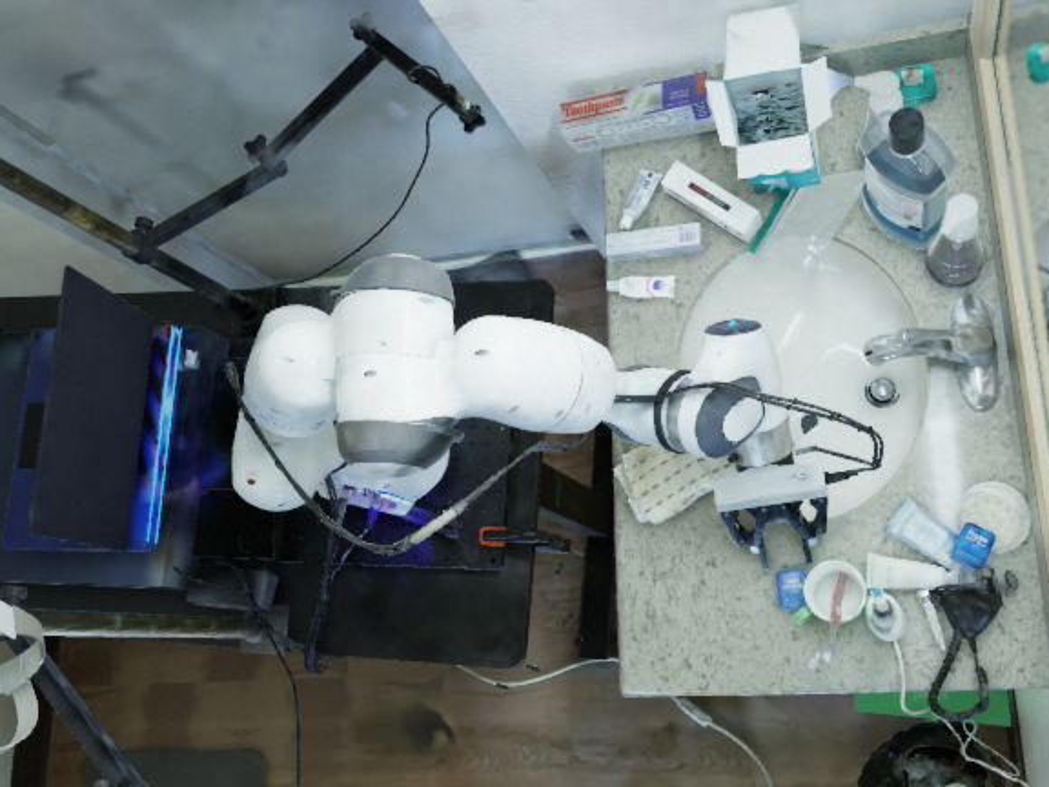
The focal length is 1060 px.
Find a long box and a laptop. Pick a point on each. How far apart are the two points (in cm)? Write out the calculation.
Long box: pixel (678, 243), depth ≈ 155.6 cm
Laptop: pixel (115, 474), depth ≈ 159.3 cm
Difference across the image ≈ 91.2 cm
Depth difference = 159.3 - 155.6 = 3.7 cm
Distance = √(difference across the image² + depth difference²) = √(91.2² + 3.7²) = 91.3 cm
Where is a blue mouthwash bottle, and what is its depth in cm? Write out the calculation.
Location: (895, 177)
Edge pixels: (865, 167), (946, 192)
Apparent size = √((946 - 865)² + (192 - 167)²) = 85 px
True size ≈ 10.7 cm
Distance = focal length · true size / apparent size = 1060 · 10.7 / 85 = 133.4 cm
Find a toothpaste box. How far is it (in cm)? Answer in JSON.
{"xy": [627, 122], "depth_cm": 156.7}
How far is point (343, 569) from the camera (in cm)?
166.3
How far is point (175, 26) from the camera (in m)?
1.703
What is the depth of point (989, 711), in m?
1.708
